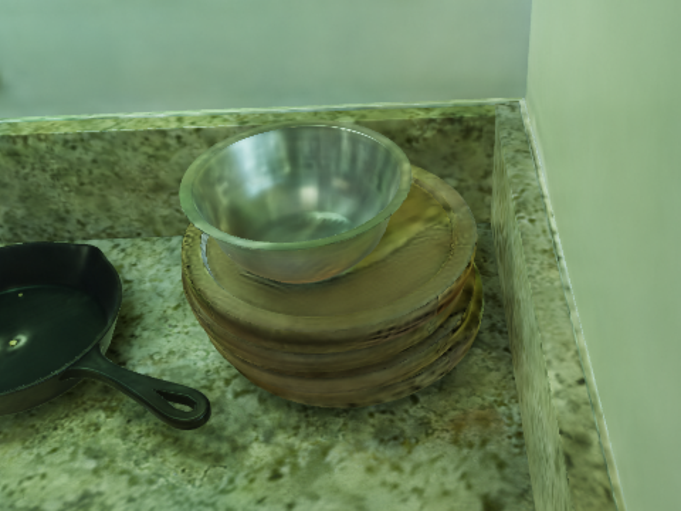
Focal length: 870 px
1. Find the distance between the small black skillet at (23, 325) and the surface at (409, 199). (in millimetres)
About 288 mm.
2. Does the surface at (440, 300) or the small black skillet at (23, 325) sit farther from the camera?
The small black skillet at (23, 325).
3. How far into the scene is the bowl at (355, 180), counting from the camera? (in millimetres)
About 575 mm.
